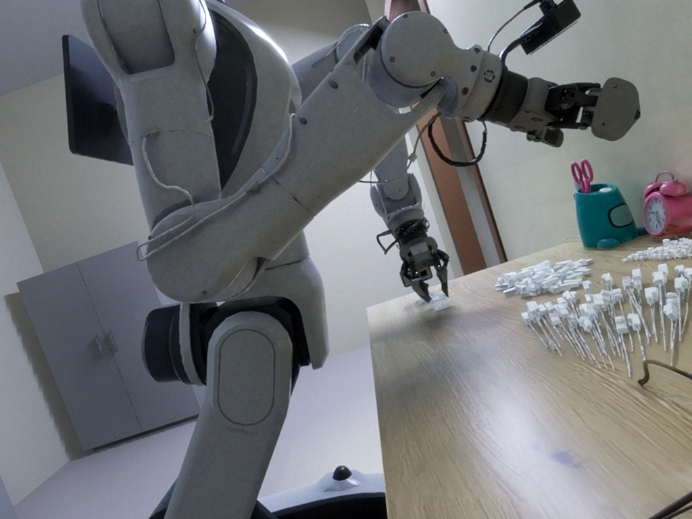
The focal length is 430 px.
Prompt: Depth check: is the teal pen holder @ column 600, row 207 in front of the pink alarm clock @ column 674, row 201 from the camera's point of view?
Response: no

Prompt: What depth does the camera see pixel column 178, row 124 at, in metres? Digits only.
Response: 0.462

Prompt: What distance separates pixel column 243, row 307 from the camera, in metres? Digits only.
Response: 0.714

Prompt: Compute the depth of pixel column 580, row 231 in camera coordinates. Measure in metres. Digits only.
Response: 0.895

